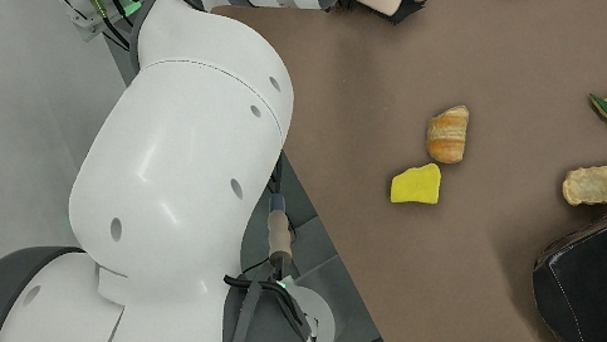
> Say the depth of the spot at (453, 250).
Approximately 78.2 cm
> how far away is the spot at (65, 299) from the camera in this shot
Approximately 29.8 cm
> How far away from the viewer does the spot at (479, 175) sit?
Approximately 77.4 cm
> How much is the distance from the spot at (587, 279) to the cream food chunk at pixel (596, 182)?
Approximately 14.0 cm
> What distance is the spot at (587, 279) from the camera at?
Approximately 66.8 cm
> the spot at (468, 229) vs the spot at (135, 230), which is further away
The spot at (468, 229)
